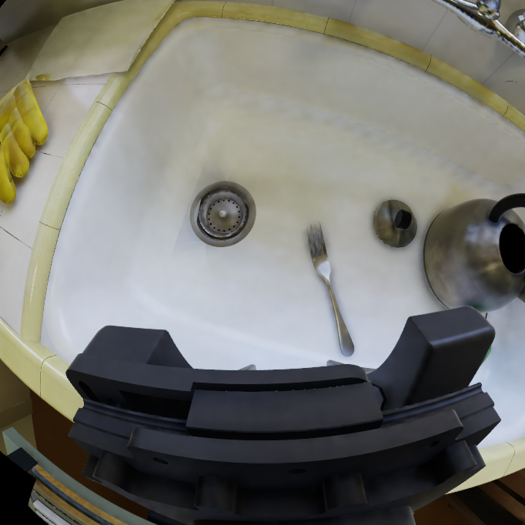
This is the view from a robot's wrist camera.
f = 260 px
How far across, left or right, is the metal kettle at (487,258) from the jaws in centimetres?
Right: 26.4 centimeters
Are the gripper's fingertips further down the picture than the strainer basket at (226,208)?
Yes
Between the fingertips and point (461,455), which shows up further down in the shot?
Point (461,455)
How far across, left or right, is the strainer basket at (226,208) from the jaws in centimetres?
Left: 9.1 centimeters
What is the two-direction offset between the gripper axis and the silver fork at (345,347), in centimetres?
Right: 8.7 centimeters / down: 15.5 centimeters
